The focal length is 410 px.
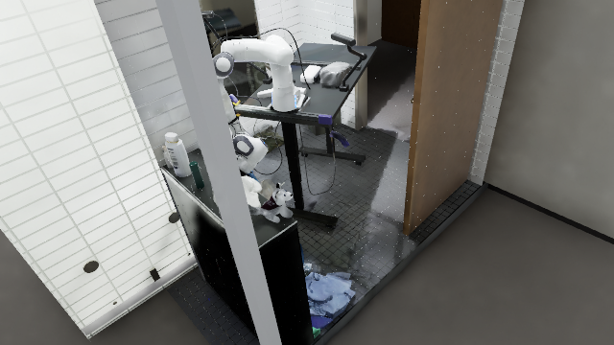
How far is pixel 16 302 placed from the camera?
8.847 ft

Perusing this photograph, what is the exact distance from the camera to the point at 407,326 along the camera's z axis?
2.316 meters

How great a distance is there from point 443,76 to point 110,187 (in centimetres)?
181.8

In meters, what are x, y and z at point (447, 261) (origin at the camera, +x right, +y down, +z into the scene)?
(0.918, 0.580, 2.649)

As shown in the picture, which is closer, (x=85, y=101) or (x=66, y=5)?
(x=66, y=5)

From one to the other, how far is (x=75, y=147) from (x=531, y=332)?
2.523m

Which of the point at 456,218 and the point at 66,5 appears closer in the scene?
the point at 66,5

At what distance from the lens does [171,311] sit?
2.532m

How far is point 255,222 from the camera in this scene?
1646mm

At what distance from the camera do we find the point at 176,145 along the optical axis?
5.983 ft

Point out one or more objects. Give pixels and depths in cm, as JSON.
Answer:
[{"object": "door", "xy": [453, 140], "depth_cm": 260.0}, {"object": "white bottle", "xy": [181, 169], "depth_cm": 190.0}, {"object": "plush husky", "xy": [281, 197], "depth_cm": 159.9}]

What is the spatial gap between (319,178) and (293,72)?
2.993ft

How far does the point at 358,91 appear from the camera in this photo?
3.549m

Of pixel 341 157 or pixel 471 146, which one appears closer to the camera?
pixel 471 146

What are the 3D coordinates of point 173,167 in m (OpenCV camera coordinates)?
(-0.657, -0.026, 1.991)

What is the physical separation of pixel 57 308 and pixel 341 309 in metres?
1.849

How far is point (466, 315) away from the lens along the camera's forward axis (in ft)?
7.660

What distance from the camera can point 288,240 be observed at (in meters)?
1.646
